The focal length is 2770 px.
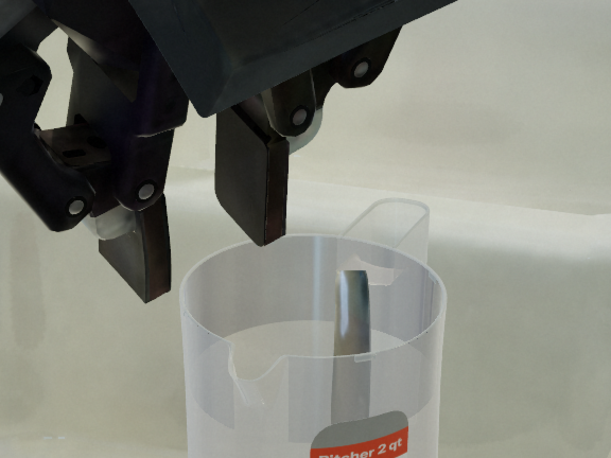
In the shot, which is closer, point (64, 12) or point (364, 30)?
point (364, 30)

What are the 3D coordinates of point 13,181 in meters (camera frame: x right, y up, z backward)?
(-0.064, 0.010, -0.607)

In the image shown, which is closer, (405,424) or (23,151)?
(23,151)

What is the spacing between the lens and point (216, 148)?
0.69 metres

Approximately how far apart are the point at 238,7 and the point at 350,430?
0.77 meters

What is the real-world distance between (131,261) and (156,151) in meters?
0.05

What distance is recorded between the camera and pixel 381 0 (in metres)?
0.49

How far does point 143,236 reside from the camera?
25.76 inches

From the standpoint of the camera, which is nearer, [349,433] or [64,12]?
[64,12]

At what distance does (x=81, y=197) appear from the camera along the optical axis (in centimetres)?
62.6

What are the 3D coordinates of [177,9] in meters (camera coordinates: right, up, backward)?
(-0.023, 0.039, -0.488)

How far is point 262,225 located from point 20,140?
0.10m

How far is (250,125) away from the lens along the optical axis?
665mm

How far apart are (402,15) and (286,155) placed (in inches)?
6.43

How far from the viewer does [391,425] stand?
125.1cm

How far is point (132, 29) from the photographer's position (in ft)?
1.98

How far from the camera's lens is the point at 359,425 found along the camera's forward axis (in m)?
1.24
